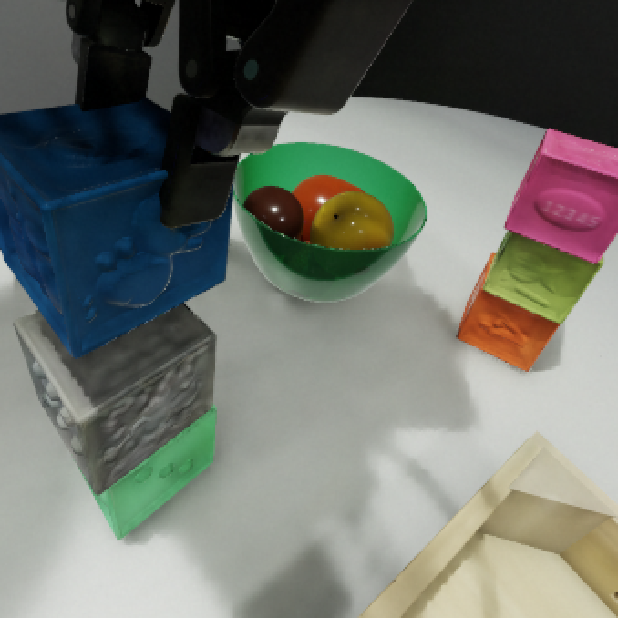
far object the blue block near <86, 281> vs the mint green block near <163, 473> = The mint green block
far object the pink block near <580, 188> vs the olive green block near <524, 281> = The olive green block
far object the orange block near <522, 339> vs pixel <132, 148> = The orange block near <522, 339>
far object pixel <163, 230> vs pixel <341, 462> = Pixel <341, 462>
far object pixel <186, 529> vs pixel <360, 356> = Pixel <360, 356>
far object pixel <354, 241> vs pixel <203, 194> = Pixel <354, 241>
